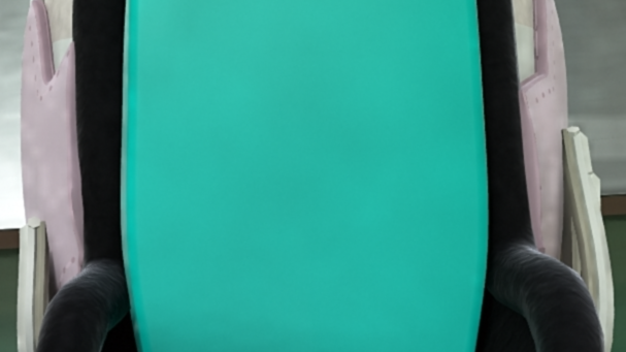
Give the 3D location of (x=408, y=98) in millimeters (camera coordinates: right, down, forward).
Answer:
(8, -7, 119)

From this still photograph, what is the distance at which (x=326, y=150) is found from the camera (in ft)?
0.390

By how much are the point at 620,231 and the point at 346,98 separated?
225mm

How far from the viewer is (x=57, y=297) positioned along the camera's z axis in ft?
0.396

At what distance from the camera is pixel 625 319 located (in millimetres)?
326

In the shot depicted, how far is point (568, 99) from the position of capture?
0.306 meters

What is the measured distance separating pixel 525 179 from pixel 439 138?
23 millimetres

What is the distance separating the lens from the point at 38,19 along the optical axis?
0.159 m

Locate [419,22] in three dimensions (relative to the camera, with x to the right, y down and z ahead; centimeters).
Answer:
(0.9, -1.3, 11.8)

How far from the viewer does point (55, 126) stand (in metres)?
0.144

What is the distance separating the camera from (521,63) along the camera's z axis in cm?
15.1

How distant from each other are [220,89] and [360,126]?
0.013 meters

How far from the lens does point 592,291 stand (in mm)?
143

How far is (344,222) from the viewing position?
119 mm

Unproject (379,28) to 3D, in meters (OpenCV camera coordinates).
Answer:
(0.006, -0.013, 0.118)
